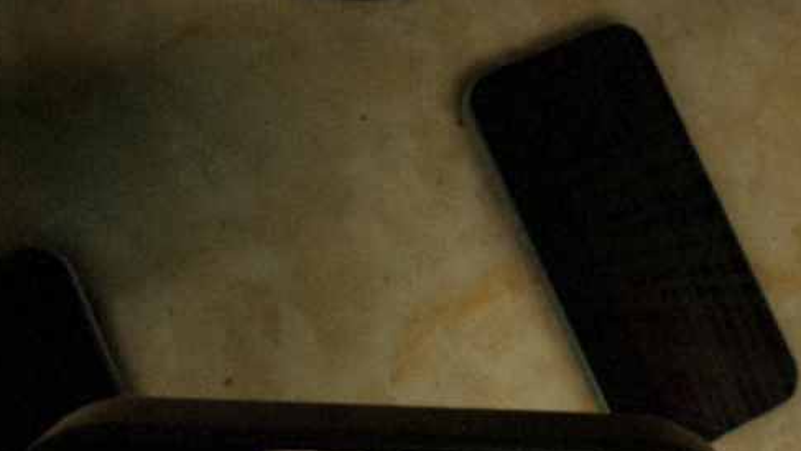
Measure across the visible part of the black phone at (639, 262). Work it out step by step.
Actual size: about 14.7 cm
Endpoints: (539, 49), (722, 438)
Apparent size = sqrt((722 - 539)^2 + (438 - 49)^2) = 430 px
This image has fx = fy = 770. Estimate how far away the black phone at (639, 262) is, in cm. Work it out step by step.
Depth = focal length * actual size / apparent size = 770 * 14.7 / 430 = 26.3 cm
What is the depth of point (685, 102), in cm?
28.6
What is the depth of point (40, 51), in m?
0.25
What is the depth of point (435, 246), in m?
0.27
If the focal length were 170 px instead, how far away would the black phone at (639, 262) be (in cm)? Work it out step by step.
Depth = focal length * actual size / apparent size = 170 * 14.7 / 430 = 5.8 cm
